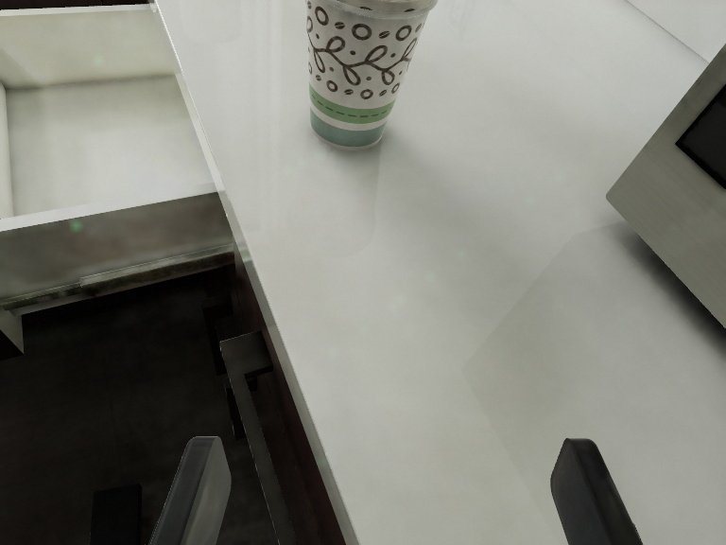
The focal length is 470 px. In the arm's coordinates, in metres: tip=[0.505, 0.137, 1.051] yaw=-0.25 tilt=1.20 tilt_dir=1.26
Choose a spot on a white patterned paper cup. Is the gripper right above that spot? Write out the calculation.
White patterned paper cup: pixel (366, 56)
Spot straight below the gripper: below the image
Gap right in the image: about 0.000 m
Gap up in the image: about 0.242 m
Image right, in the arm's axes = (cos(yaw), sin(yaw)) = (cos(-0.25), sin(-0.25)) = (0.969, -0.247)
Image up, in the arm's axes = (-sin(yaw), cos(yaw)) = (0.247, 0.969)
Move = gap right * image right + gap up * image up = 0.000 * (0.969, -0.247) + 0.242 * (0.247, 0.969) = (0.060, 0.234) m
New position = tip + move = (0.505, 0.137) + (0.060, 0.234) = (0.565, 0.371) m
Length of the move = sqrt(0.060^2 + 0.234^2) = 0.242 m
Lined up (within 0.02 m)? 0.242 >= 0.02, so no
